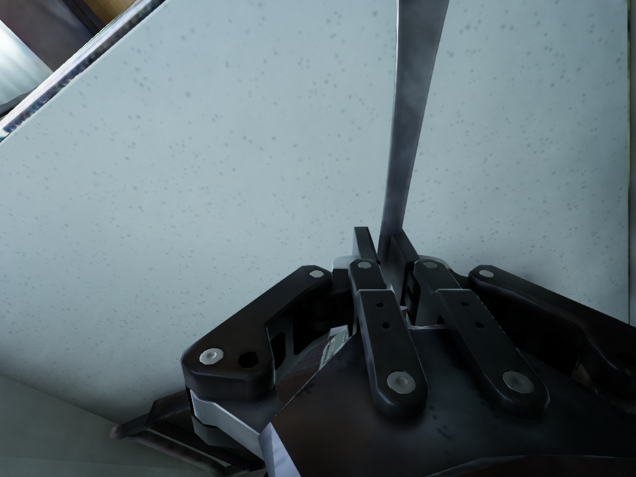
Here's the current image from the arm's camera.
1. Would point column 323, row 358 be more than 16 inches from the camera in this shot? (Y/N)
N
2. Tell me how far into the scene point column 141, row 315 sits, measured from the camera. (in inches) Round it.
The depth is 14 inches.
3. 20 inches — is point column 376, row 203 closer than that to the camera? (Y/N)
Y
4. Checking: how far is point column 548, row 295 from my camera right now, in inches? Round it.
About 4 inches from the camera.
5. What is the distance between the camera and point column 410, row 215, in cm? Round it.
Point column 410, row 215 sits about 27 centimeters away.
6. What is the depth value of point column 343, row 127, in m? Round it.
Looks like 0.23 meters.
